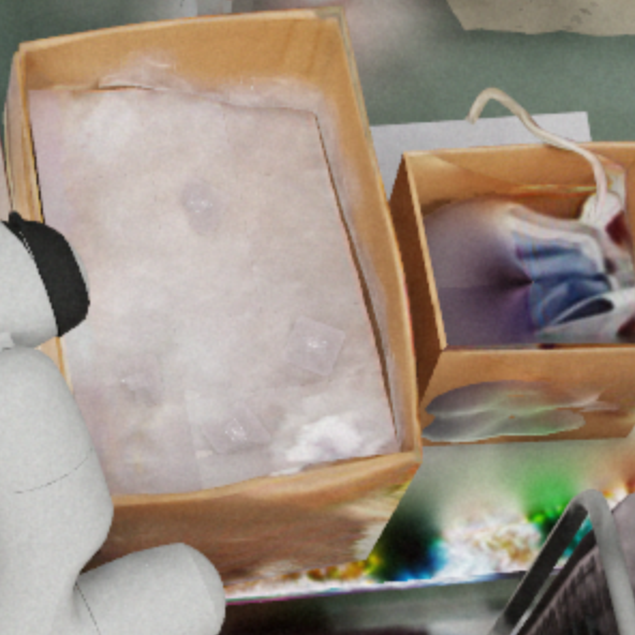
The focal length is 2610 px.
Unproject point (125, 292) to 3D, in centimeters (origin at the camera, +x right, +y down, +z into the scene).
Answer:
(-21.7, -2.8, 294.8)

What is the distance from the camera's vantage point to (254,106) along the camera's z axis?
10.331ft

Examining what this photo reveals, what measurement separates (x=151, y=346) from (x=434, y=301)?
322 mm

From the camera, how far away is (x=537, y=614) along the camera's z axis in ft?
10.09

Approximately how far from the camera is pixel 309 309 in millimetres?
2990

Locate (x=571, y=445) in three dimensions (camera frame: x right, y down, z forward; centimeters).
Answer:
(32.0, 16.1, 328.8)

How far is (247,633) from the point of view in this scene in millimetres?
3627

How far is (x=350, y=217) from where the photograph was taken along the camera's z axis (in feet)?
10.07

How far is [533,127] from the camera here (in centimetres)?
302.7

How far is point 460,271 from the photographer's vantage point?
121.11 inches

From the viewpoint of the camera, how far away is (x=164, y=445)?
112.92 inches

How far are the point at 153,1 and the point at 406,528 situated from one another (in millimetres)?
1097

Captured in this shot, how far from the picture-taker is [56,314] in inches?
92.71

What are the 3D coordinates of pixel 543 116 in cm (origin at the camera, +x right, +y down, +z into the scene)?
(30.0, -26.5, 344.4)

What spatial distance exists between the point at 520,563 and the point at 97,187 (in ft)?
2.35
